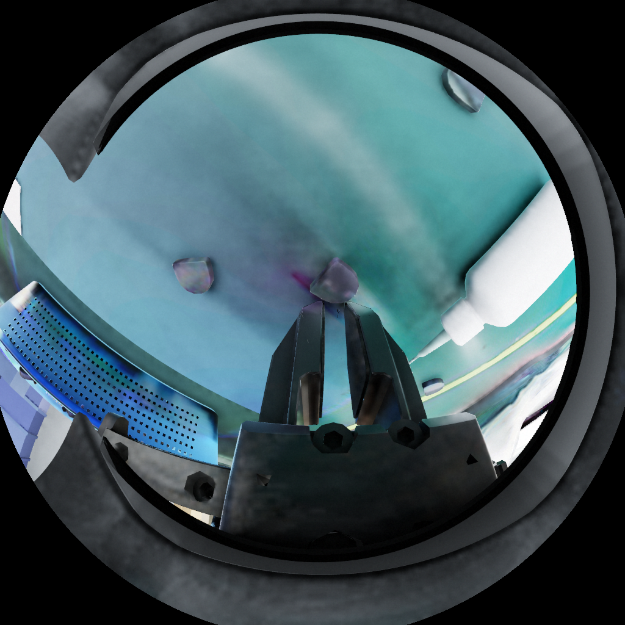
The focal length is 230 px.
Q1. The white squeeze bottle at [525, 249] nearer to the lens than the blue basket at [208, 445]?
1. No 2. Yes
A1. 2.

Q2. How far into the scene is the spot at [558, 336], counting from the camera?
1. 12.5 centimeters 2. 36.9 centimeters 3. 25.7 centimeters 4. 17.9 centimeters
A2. 1.

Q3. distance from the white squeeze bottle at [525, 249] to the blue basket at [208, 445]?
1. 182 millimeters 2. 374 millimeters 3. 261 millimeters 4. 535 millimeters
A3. 3.

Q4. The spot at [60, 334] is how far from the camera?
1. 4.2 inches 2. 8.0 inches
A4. 1.

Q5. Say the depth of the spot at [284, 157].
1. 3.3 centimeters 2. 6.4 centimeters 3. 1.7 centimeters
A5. 2.

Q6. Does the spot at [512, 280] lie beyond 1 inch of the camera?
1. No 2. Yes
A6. 2.

